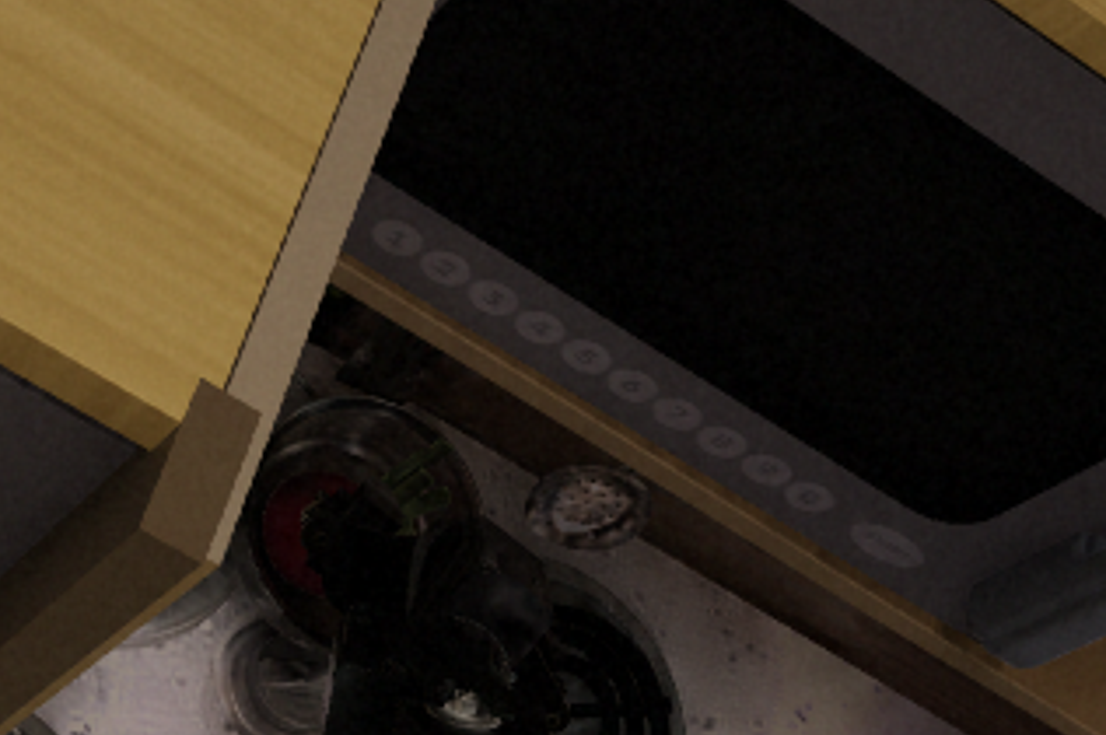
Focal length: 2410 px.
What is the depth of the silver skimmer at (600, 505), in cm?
89.9
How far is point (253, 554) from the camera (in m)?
0.864
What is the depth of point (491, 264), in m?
0.657
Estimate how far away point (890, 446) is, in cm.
67.9
